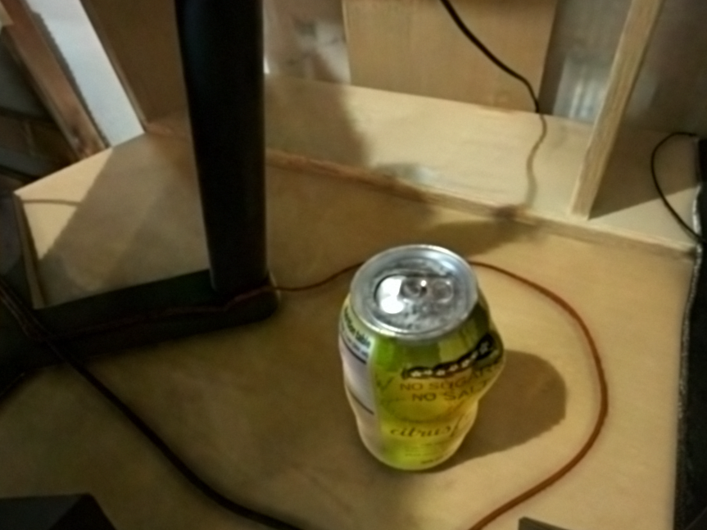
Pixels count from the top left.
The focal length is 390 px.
Say which is more distant from the camera: the orange cable at 595,432 or the black cable at 447,4.
[A] the black cable [B] the orange cable
A
Let me know whether the yellow soda can exceeds 3.2 centimetres in width.
[A] No [B] Yes
B
For this photo, is the yellow soda can or the dark cable at 177,462 closer to the camera?
[A] the dark cable [B] the yellow soda can
B
